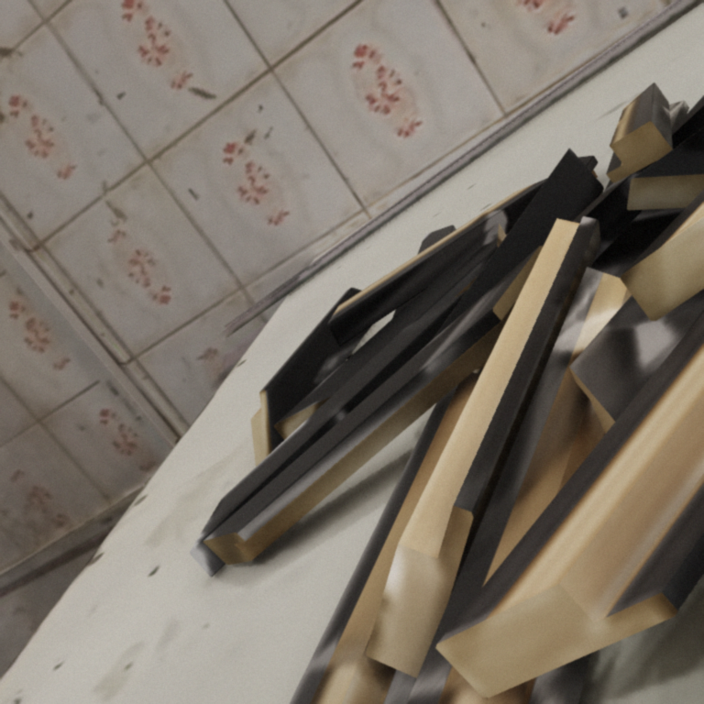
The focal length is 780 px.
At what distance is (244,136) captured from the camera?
725 mm

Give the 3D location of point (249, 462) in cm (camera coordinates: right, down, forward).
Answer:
(-4.0, 4.3, 30.0)

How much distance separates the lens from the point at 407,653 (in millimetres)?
121

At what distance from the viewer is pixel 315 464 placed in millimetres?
193

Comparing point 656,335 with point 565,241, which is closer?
point 656,335

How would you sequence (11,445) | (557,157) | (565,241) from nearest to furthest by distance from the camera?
1. (565,241)
2. (557,157)
3. (11,445)

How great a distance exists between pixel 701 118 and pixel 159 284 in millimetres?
642

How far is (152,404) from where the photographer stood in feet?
2.760

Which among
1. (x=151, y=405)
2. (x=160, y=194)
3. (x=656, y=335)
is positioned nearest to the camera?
(x=656, y=335)

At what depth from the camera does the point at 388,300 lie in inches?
11.54

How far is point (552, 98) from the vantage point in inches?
23.13

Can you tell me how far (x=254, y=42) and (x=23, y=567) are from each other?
690 mm

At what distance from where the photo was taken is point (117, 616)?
0.817ft

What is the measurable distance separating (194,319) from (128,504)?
25.1cm

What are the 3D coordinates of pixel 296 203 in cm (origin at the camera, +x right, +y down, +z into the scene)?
(-5.3, -14.2, 74.2)

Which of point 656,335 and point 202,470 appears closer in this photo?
point 656,335

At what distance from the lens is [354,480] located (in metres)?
0.216

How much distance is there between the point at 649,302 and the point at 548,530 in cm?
5.4

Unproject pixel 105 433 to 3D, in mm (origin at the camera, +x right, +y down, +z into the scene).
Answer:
(-279, 92, 880)

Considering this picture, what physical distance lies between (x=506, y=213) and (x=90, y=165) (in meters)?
0.561

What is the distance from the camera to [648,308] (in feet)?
0.441

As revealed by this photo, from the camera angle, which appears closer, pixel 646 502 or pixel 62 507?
pixel 646 502

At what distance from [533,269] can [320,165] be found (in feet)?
1.898
